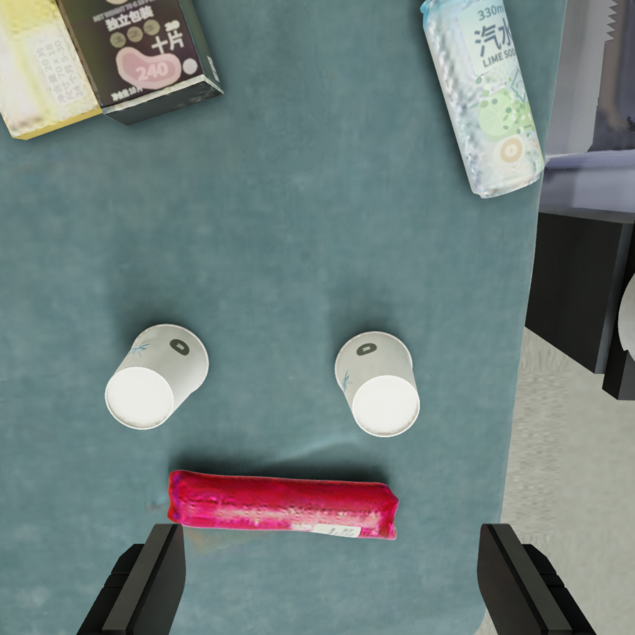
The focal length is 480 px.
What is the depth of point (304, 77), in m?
0.38
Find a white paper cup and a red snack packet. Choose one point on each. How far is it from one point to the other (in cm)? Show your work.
White paper cup: at (392, 386), depth ≈ 37.2 cm
Red snack packet: at (301, 508), depth ≈ 44.0 cm
Offset across the image ≈ 14.1 cm
Depth offset = 44.0 − 37.2 = 6.8 cm
Straight-line distance = √(offset across the image² + depth offset²) = √(14.1² + 6.8²) = 15.7 cm
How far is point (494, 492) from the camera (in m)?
0.49
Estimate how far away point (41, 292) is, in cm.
42.9
